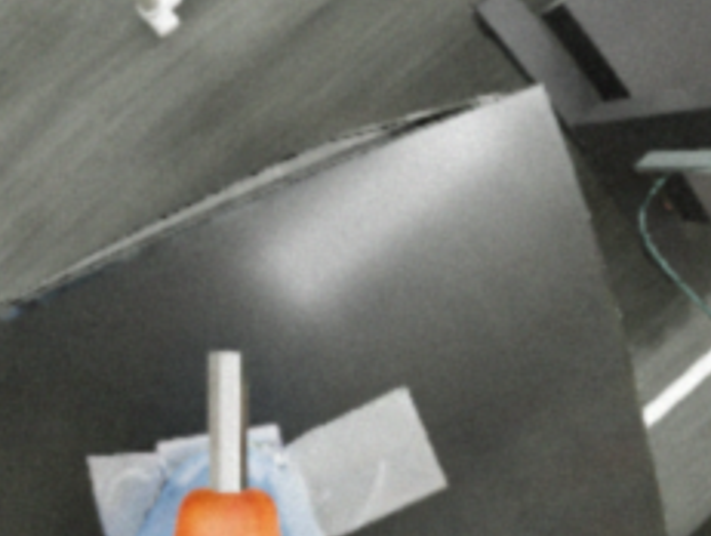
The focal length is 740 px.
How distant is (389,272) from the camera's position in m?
0.271

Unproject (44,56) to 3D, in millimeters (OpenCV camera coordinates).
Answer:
(-511, -365, 1130)

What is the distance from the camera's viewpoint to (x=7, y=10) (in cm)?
110.9

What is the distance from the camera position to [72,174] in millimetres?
1162

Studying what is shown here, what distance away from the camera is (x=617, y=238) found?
1.332m

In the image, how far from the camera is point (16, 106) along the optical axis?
1132mm

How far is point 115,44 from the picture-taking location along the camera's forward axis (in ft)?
3.767

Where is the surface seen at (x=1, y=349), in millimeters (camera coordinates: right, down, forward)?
(-132, 29, 252)

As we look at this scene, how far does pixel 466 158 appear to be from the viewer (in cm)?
27.1

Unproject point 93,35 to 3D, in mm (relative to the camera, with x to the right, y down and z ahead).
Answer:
(-426, -397, 1140)

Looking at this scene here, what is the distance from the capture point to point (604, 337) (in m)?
0.289

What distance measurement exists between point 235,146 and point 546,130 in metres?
0.977

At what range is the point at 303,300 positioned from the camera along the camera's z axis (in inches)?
10.53
